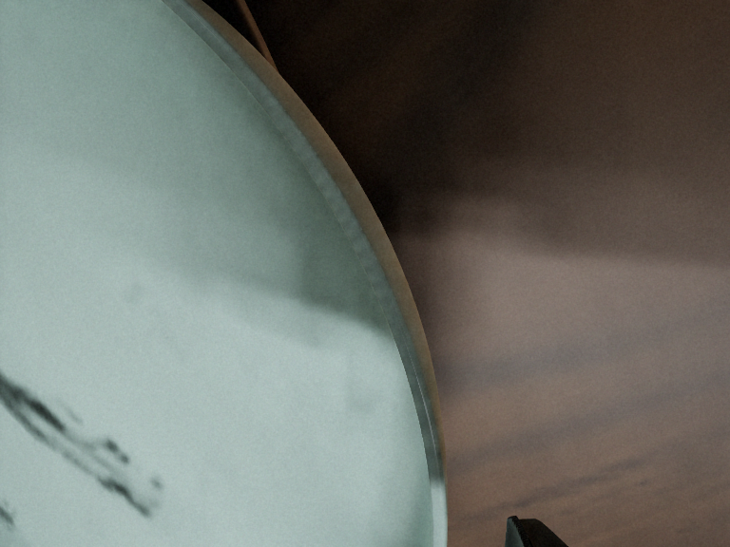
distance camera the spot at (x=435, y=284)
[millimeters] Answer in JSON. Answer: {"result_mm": 147}
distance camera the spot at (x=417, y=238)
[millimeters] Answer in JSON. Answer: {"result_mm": 144}
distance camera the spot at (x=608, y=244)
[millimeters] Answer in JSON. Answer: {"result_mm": 134}
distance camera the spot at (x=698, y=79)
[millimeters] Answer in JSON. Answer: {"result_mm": 119}
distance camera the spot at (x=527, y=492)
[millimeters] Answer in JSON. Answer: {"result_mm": 160}
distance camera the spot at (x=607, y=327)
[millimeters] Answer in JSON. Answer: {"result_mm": 140}
